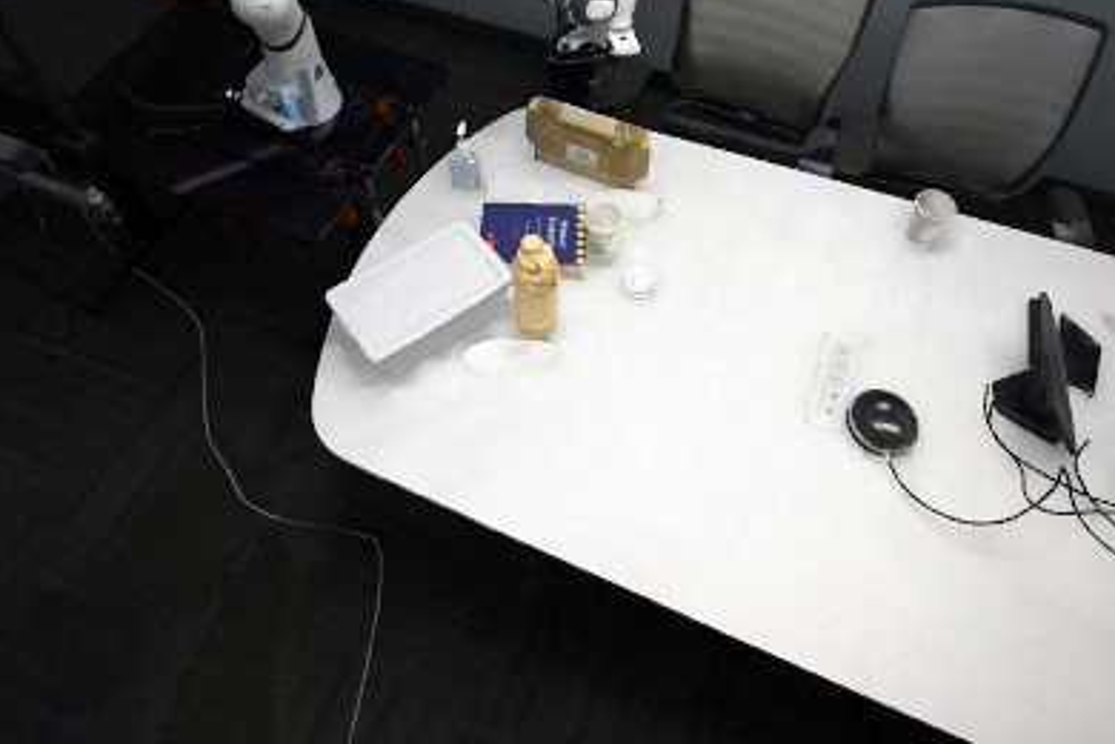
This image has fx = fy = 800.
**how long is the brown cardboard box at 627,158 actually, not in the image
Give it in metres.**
Roughly 0.3 m

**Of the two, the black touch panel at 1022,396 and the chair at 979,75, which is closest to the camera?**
The black touch panel

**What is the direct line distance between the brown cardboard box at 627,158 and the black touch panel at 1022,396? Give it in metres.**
Roughly 1.0 m

